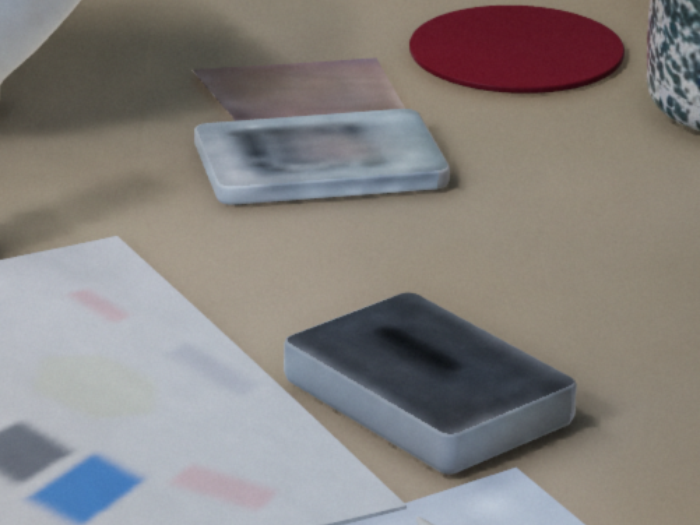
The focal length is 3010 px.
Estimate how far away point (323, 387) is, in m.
1.022
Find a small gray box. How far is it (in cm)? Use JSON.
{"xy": [422, 402], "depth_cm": 99.4}
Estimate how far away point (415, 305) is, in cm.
105.6
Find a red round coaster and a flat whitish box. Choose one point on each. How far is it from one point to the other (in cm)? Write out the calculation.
Red round coaster: pixel (531, 59), depth ≈ 128.4 cm
Flat whitish box: pixel (377, 154), depth ≈ 118.8 cm
Offset in the image plane ≈ 8.6 cm
Depth offset = 128.4 − 118.8 = 9.6 cm
Straight-line distance = √(offset in the image plane² + depth offset²) = √(8.6² + 9.6²) = 12.9 cm
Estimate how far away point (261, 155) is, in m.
1.188
